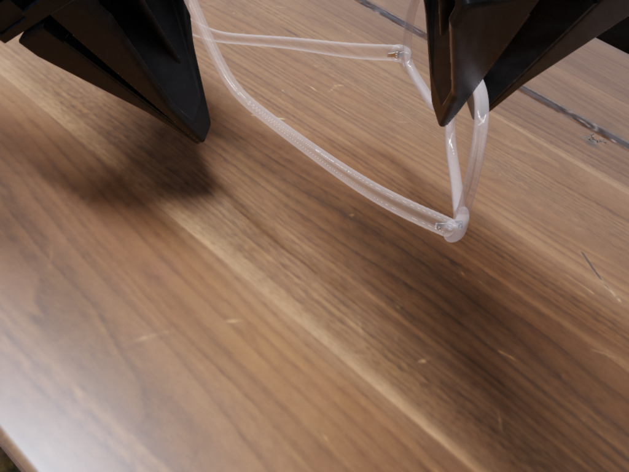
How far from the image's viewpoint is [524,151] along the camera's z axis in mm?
374

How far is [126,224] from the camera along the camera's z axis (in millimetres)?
231

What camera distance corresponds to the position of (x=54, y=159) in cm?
24.8

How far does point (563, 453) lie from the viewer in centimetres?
20.5

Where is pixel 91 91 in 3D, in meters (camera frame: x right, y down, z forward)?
(-0.137, -0.089, 0.294)

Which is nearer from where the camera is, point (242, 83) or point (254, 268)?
point (254, 268)

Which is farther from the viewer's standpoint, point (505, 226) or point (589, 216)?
point (589, 216)

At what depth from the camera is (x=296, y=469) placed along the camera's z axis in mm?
174

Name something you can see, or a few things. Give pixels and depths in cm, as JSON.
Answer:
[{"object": "clear glasses", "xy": [466, 158], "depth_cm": 19.4}]

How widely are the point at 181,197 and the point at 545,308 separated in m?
0.21

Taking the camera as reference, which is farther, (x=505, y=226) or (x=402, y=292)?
(x=505, y=226)

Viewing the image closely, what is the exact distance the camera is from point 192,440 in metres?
0.17

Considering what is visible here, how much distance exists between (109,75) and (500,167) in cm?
27.0

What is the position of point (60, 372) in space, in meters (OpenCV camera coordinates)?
(-0.095, 0.051, 0.177)

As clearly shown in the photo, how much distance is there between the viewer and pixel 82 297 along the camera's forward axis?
20.0 centimetres

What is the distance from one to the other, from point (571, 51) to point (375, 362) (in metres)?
0.14

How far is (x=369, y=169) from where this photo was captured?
12.16 inches

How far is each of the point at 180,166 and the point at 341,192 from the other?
9.5 centimetres
